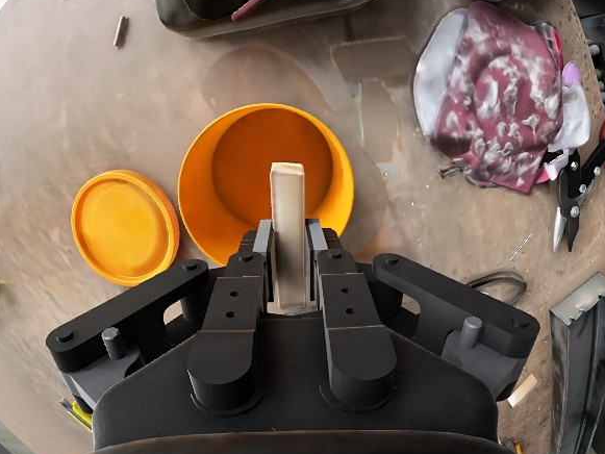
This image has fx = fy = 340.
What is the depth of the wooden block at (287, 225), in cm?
15.5
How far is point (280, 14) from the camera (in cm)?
21.9
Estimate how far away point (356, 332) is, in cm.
6.3
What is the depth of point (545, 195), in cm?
30.2
